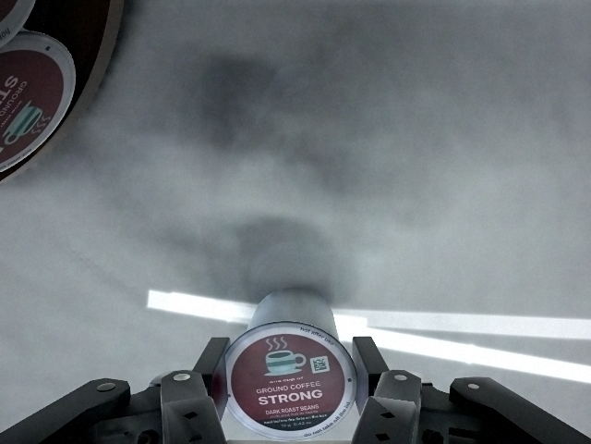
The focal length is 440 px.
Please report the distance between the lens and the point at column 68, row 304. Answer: ~7.7 in
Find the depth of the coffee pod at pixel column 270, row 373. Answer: ~6.2 in
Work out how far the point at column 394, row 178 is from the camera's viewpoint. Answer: ~6.9 in
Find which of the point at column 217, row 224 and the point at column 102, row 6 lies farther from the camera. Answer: the point at column 217, row 224
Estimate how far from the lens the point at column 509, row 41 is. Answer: ~6.3 in
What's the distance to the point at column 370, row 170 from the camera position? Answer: ~6.9 in
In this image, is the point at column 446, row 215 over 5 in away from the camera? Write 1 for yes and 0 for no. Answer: 1
